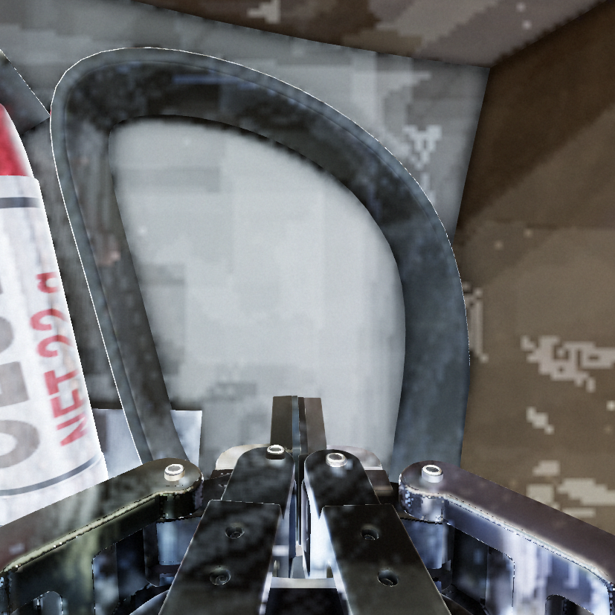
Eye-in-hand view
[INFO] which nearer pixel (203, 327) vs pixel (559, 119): pixel (559, 119)
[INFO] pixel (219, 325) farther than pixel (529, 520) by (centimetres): 11
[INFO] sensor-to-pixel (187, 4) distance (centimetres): 17
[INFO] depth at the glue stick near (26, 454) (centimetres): 15
